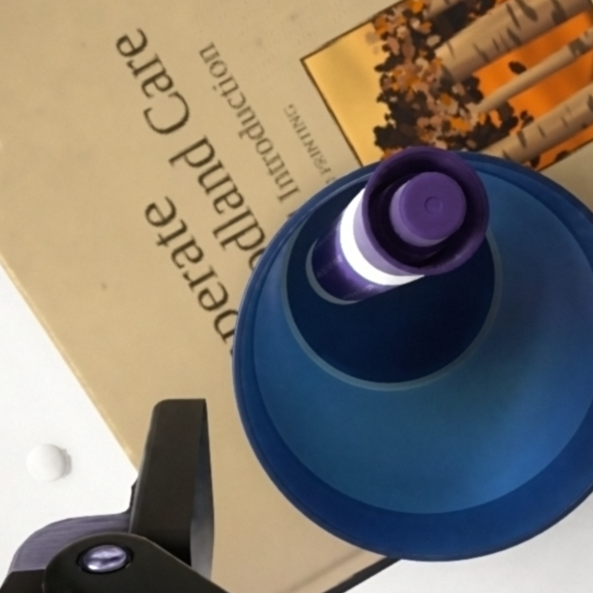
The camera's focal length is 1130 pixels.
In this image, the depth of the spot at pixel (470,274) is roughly 27.7 cm.
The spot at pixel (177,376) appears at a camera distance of 28.4 cm.
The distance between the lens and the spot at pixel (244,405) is 20.0 cm.
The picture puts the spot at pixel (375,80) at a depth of 27.1 cm.
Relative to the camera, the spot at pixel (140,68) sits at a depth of 26.9 cm.
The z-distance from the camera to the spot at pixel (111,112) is 27.1 cm.
